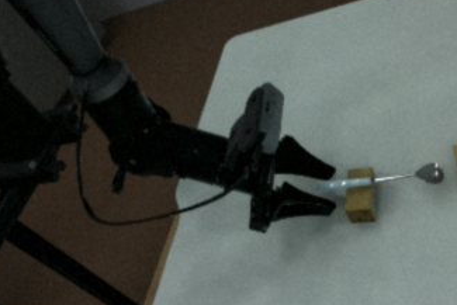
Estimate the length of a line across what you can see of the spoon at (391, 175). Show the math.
Physical size ≈ 13.1 cm
Edges: (325, 181), (444, 172)
Apparent size = sqrt((444 - 325)^2 + (181 - 172)^2) = 119 px
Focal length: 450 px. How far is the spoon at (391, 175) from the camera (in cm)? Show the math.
Distance from the camera = focal length * physical size / apparent size = 450 * 13.1 / 119 = 49.5 cm
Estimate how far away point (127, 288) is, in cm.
167.5
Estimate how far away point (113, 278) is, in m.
1.736
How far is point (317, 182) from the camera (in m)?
0.594
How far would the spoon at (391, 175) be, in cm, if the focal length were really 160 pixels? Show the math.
Distance from the camera = focal length * physical size / apparent size = 160 * 13.1 / 119 = 17.6 cm
